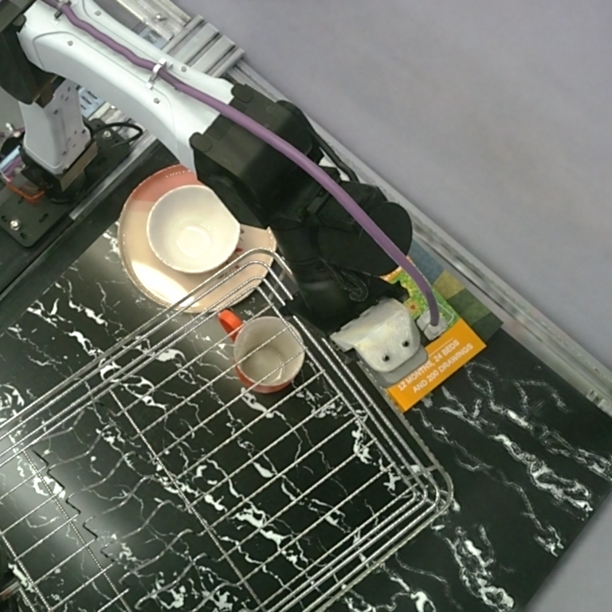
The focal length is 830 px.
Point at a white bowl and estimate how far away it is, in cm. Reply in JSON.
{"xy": [203, 219], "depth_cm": 108.9}
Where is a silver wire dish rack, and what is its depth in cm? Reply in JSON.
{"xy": [402, 532], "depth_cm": 77.7}
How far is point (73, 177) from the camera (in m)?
0.994
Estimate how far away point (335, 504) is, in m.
1.012
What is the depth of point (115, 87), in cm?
63.7
